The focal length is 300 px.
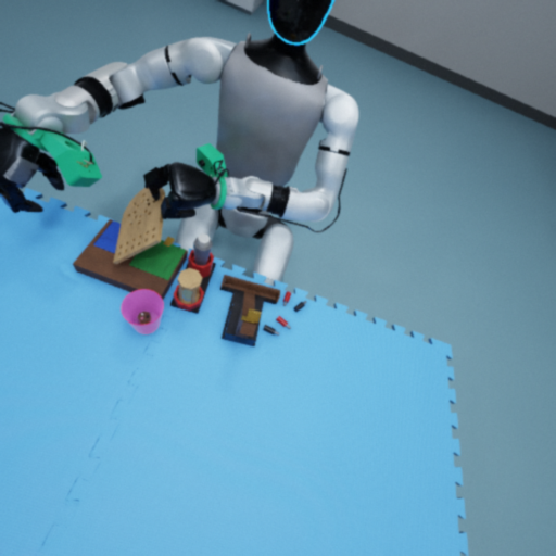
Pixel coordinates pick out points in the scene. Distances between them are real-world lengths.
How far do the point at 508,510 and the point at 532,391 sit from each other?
1.636 ft

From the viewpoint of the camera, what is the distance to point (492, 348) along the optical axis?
4.350 feet

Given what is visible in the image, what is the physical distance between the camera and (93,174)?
1.681 ft

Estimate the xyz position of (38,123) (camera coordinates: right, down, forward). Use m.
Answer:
(-0.379, -0.245, 0.481)

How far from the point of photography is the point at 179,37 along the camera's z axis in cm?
190.4

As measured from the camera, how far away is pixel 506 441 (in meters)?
1.124

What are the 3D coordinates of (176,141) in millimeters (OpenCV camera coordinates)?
(-483, -649, 1443)

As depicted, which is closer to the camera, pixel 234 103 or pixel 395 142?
pixel 234 103

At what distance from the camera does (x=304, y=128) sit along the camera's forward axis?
0.610m

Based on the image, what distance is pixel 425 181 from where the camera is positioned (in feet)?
5.988

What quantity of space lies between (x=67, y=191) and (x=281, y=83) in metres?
1.007

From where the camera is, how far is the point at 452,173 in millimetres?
1955

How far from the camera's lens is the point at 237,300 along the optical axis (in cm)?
71.2

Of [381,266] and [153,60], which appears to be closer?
[153,60]

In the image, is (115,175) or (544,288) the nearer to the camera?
(115,175)

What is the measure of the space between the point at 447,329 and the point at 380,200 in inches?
29.01

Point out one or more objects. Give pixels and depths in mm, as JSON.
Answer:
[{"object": "sandglass", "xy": [189, 294], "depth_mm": 646}, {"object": "easel", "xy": [241, 290], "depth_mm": 720}, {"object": "pink cup", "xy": [134, 303], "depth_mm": 600}]

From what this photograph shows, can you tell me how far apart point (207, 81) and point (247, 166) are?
177 millimetres
